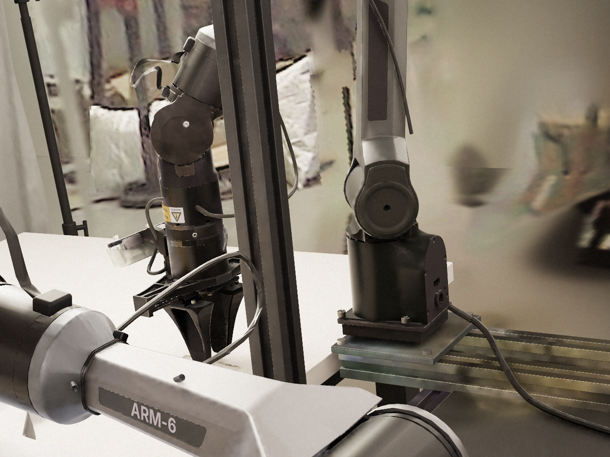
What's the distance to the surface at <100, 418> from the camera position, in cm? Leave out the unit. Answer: 107.7
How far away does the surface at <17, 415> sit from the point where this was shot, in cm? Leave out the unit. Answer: 65.5
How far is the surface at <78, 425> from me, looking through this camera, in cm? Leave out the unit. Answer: 106.4
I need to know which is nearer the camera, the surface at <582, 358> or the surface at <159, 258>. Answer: surface at <582, 358>
